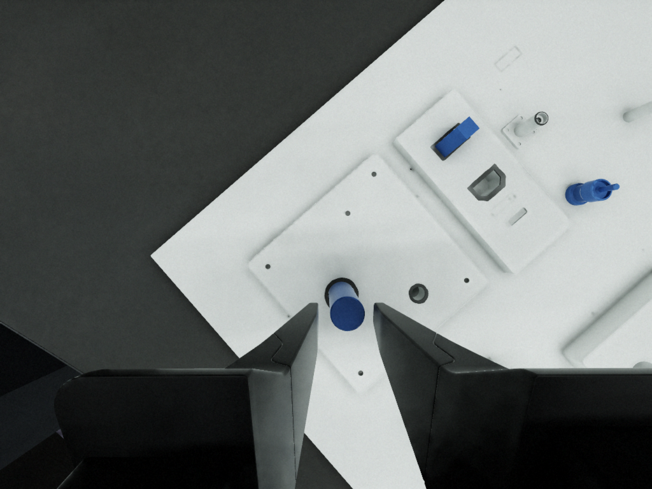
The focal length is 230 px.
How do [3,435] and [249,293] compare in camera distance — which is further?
[3,435]

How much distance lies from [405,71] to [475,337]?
0.187m

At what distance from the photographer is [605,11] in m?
0.156

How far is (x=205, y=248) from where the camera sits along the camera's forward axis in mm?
154

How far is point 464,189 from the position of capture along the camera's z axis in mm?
146

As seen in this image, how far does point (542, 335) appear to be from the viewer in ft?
0.507

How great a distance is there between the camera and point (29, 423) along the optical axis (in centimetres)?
28.2

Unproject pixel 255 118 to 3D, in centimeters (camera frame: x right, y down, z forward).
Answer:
(-5.1, -9.0, 16.2)

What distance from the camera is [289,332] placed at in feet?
0.238

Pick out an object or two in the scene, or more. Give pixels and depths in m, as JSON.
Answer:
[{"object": "blue stepped cylinder", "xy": [579, 193], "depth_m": 0.148}, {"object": "blue block", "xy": [452, 139], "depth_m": 0.135}]

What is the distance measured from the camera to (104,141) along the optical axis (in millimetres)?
162

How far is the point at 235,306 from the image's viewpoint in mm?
154

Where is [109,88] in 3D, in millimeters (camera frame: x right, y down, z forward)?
(-154, -111, 162)

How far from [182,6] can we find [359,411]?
0.310m

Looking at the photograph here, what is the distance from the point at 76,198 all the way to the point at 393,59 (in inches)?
9.52

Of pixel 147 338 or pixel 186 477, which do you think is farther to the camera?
pixel 147 338

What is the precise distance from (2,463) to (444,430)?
523 millimetres

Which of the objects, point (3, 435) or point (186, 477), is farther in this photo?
point (3, 435)
